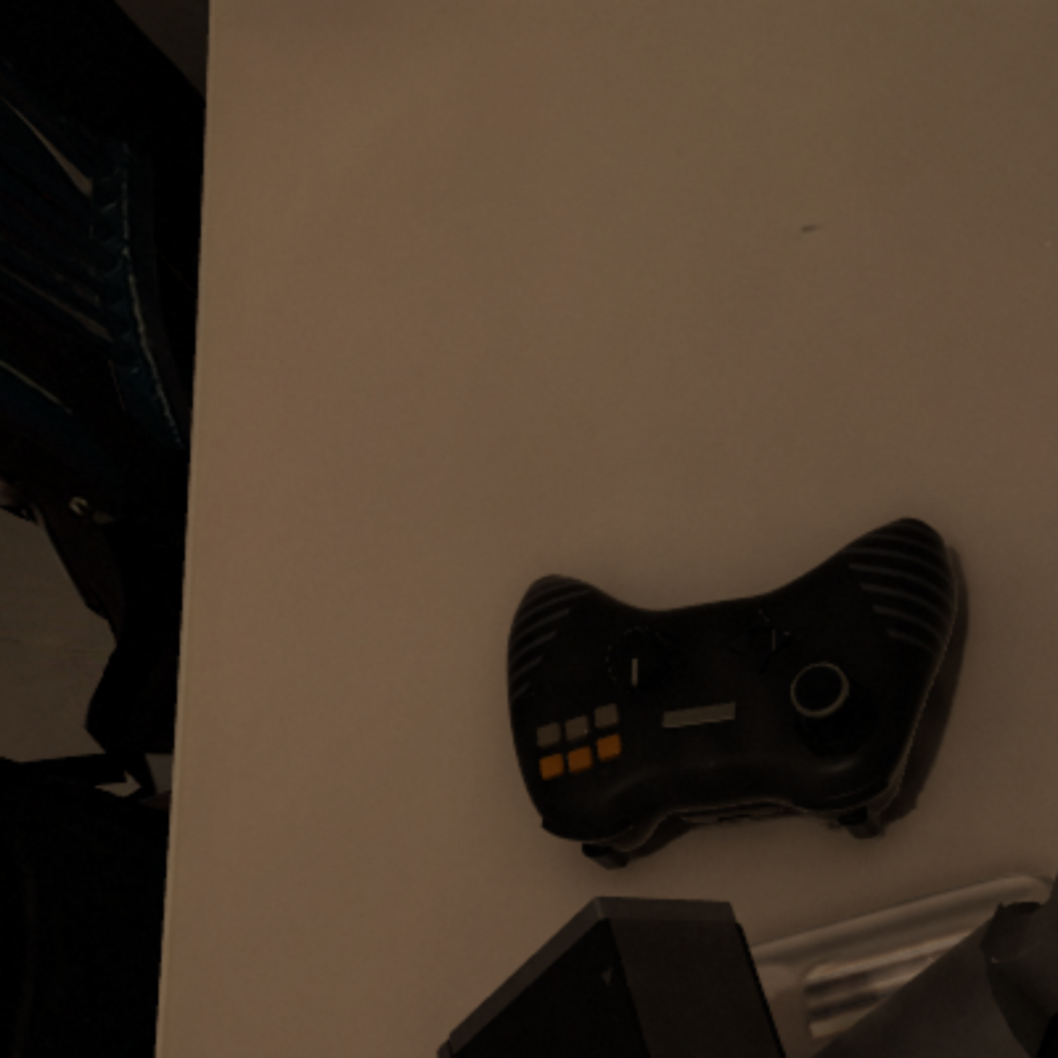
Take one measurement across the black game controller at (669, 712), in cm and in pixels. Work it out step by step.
True span ≈ 13.9 cm
Opposite edges: (513, 737), (938, 670)
Span in the image = √((938 − 513)² + (737 − 670)²) = 430 px
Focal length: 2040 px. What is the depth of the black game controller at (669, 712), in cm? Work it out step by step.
Distance = focal length × true span ÷ span in the image = 2040 × 13.9 ÷ 430 = 65.9 cm
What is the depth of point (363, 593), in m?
0.761
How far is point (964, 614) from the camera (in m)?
0.679
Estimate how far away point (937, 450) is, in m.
0.716
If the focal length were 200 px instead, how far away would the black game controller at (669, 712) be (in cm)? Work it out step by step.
Distance = focal length × true span ÷ span in the image = 200 × 13.9 ÷ 430 = 6.5 cm
